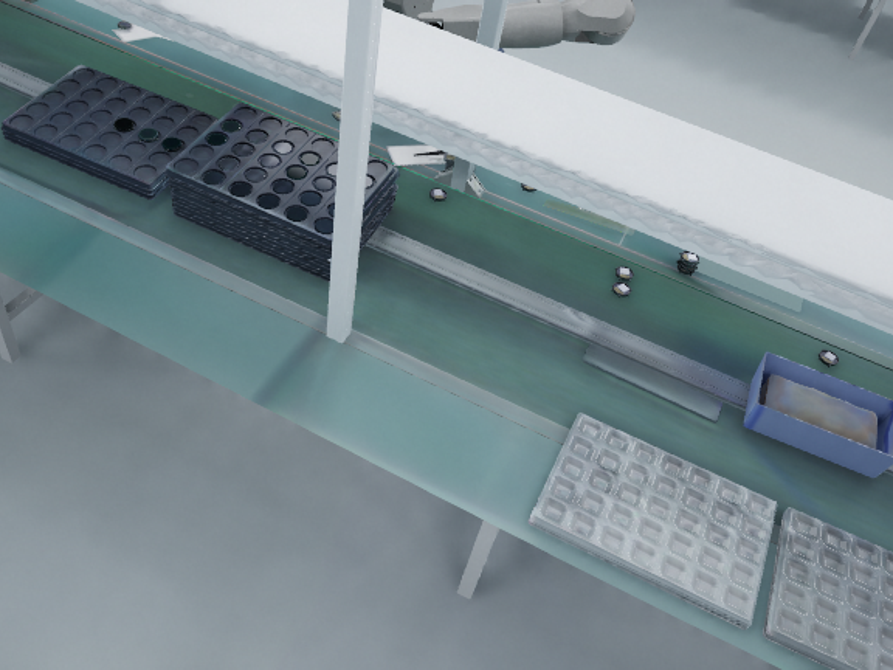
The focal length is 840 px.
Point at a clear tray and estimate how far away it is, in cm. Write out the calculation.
Pixel: (627, 493)
Edge pixels: (552, 468), (764, 567)
Apparent size = sqrt((764 - 552)^2 + (567 - 468)^2) = 234 px
True size ≈ 40.1 cm
Depth = focal length * true size / apparent size = 840 * 40.1 / 234 = 143.9 cm
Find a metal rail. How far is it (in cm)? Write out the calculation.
Pixel: (593, 331)
Edge pixels: (372, 236), (748, 398)
Apparent size = sqrt((748 - 372)^2 + (398 - 236)^2) = 409 px
True size ≈ 89.2 cm
Depth = focal length * true size / apparent size = 840 * 89.2 / 409 = 183.2 cm
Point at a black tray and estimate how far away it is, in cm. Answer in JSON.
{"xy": [193, 176], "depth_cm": 176.3}
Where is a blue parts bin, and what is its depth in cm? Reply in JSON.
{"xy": [836, 407], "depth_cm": 167.1}
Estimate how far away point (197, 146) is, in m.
1.831
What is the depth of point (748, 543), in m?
1.491
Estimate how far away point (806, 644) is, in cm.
137.3
